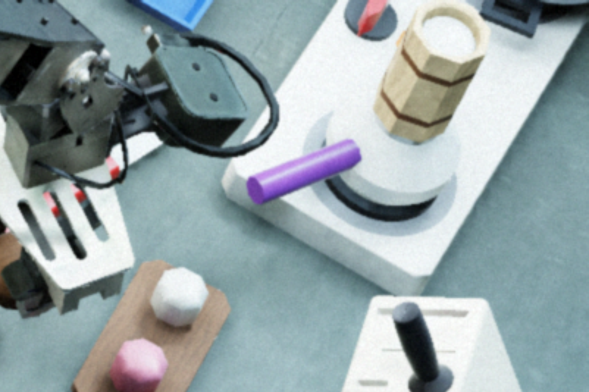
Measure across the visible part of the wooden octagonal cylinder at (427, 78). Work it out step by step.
Real size ~ 8.5 cm
Opposite edges: (398, 136), (465, 4)
Size in pixels = sqrt((465 - 398)**2 + (136 - 4)**2) = 148 px
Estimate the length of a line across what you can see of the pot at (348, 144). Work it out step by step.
Real size ~ 5.9 cm
Opposite edges: (353, 190), (354, 89)
Size in pixels = sqrt((354 - 353)**2 + (190 - 89)**2) = 101 px
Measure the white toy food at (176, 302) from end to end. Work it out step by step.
Real size ~ 3.1 cm
Opposite edges: (166, 322), (192, 271)
Size in pixels = sqrt((192 - 166)**2 + (322 - 271)**2) = 57 px
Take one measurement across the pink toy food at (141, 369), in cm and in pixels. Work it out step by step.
Real size ~ 2.7 cm
Opposite edges: (116, 357), (161, 380)
Size in pixels = sqrt((161 - 116)**2 + (380 - 357)**2) = 51 px
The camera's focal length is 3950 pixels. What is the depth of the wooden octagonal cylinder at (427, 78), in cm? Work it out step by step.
Distance = focal length * real size / size in pixels = 3950 * 8.5 / 148 = 226.9 cm
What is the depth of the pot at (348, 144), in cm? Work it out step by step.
Distance = focal length * real size / size in pixels = 3950 * 5.9 / 101 = 230.7 cm
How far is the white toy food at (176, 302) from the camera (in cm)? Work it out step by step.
Distance = focal length * real size / size in pixels = 3950 * 3.1 / 57 = 214.8 cm
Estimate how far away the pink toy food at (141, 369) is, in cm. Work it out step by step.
Distance = focal length * real size / size in pixels = 3950 * 2.7 / 51 = 209.1 cm
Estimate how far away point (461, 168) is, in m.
2.263
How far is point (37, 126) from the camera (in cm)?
197.0
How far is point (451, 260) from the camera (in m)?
2.256
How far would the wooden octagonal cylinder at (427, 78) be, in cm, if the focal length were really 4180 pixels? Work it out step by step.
Distance = focal length * real size / size in pixels = 4180 * 8.5 / 148 = 240.1 cm
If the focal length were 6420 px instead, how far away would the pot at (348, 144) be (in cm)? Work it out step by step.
Distance = focal length * real size / size in pixels = 6420 * 5.9 / 101 = 375.0 cm
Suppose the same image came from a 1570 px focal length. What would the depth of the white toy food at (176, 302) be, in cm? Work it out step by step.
Distance = focal length * real size / size in pixels = 1570 * 3.1 / 57 = 85.4 cm
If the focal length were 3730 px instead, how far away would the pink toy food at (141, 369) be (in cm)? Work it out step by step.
Distance = focal length * real size / size in pixels = 3730 * 2.7 / 51 = 197.5 cm
